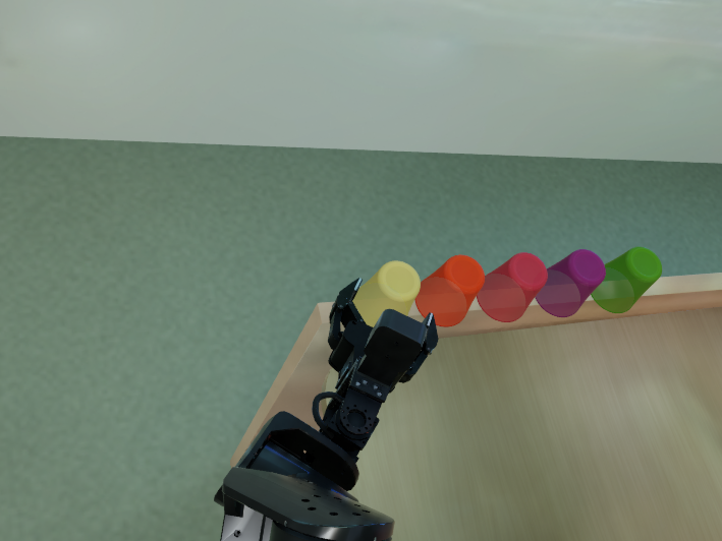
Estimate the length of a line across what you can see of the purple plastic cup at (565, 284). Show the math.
Actual size ≈ 10.4 cm
Opposite edges: (544, 310), (593, 252)
Size in the image = sqrt((593 - 544)^2 + (310 - 252)^2) = 76 px
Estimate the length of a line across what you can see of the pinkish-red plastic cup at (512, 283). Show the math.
Actual size ≈ 10.3 cm
Opposite edges: (489, 316), (533, 254)
Size in the image = sqrt((533 - 489)^2 + (316 - 254)^2) = 76 px
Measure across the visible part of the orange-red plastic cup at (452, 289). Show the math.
Actual size ≈ 6.9 cm
Opposite edges: (428, 276), (472, 301)
Size in the image = sqrt((472 - 428)^2 + (301 - 276)^2) = 51 px
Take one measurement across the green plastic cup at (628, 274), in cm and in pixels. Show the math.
Actual size ≈ 10.4 cm
Opposite edges: (599, 305), (651, 250)
Size in the image = sqrt((651 - 599)^2 + (305 - 250)^2) = 76 px
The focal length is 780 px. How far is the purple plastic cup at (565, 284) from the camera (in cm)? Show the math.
Depth = focal length * actual size / size in the image = 780 * 10.4 / 76 = 106.7 cm
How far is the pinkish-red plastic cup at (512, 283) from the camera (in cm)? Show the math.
Depth = focal length * actual size / size in the image = 780 * 10.3 / 76 = 105.7 cm
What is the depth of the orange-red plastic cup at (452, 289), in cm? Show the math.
Depth = focal length * actual size / size in the image = 780 * 6.9 / 51 = 105.5 cm
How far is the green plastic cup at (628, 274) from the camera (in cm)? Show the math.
Depth = focal length * actual size / size in the image = 780 * 10.4 / 76 = 106.7 cm
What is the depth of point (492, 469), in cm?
104.8
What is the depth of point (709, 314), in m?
1.257
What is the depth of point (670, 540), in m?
1.081
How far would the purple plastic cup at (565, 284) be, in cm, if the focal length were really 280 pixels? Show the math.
Depth = focal length * actual size / size in the image = 280 * 10.4 / 76 = 38.3 cm
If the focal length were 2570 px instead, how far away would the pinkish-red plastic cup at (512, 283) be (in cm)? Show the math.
Depth = focal length * actual size / size in the image = 2570 * 10.3 / 76 = 348.3 cm
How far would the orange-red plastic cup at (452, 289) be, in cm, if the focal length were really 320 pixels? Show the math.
Depth = focal length * actual size / size in the image = 320 * 6.9 / 51 = 43.3 cm
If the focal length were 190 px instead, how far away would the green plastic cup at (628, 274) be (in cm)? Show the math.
Depth = focal length * actual size / size in the image = 190 * 10.4 / 76 = 26.0 cm
